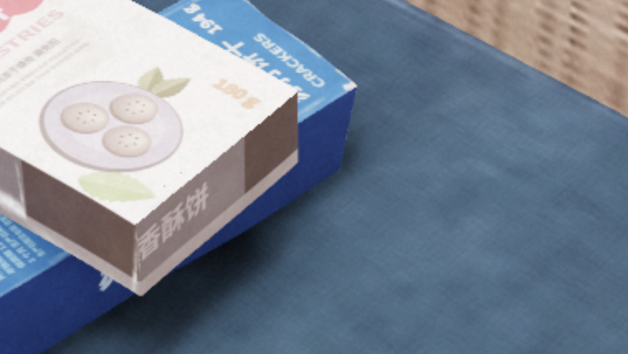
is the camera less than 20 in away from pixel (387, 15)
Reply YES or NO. NO
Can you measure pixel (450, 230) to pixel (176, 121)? 6 in
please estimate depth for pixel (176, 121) 35 in
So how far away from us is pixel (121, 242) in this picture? 34 in
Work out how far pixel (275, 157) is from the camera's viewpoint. 36 in
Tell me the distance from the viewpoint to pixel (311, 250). 38 in
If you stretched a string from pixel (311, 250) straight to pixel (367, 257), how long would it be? 1 in
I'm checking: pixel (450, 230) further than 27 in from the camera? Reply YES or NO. YES
